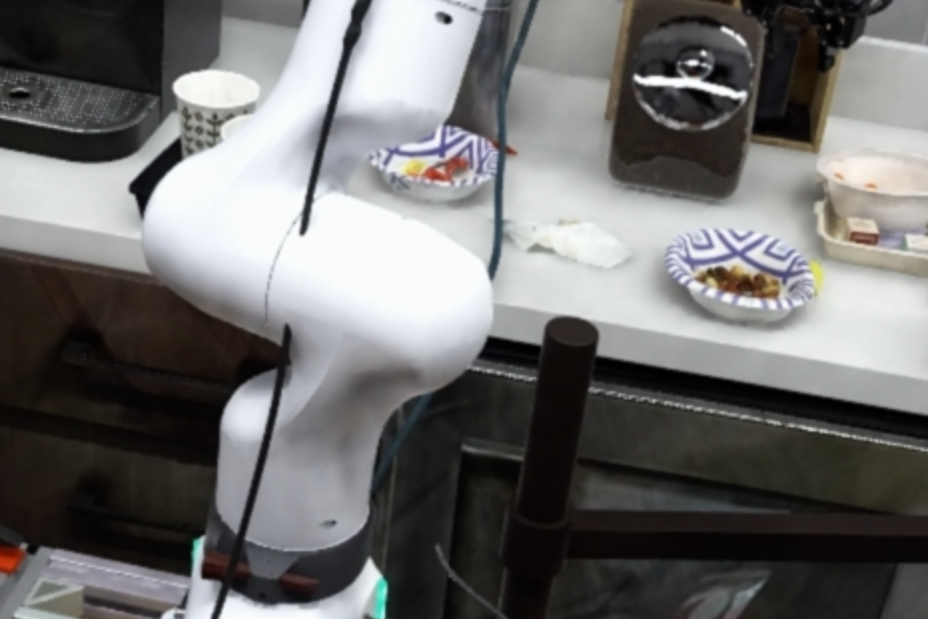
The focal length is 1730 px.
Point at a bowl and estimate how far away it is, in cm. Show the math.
Location: (711, 242)
Edge pixels: (672, 276), (814, 276)
Apparent size = 814 - 672 = 142 px
Real size: about 14.9 cm
Depth = focal length * real size / apparent size = 1730 * 14.9 / 142 = 181.5 cm
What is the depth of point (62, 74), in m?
1.944
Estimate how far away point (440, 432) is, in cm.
172.3
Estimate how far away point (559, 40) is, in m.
2.180
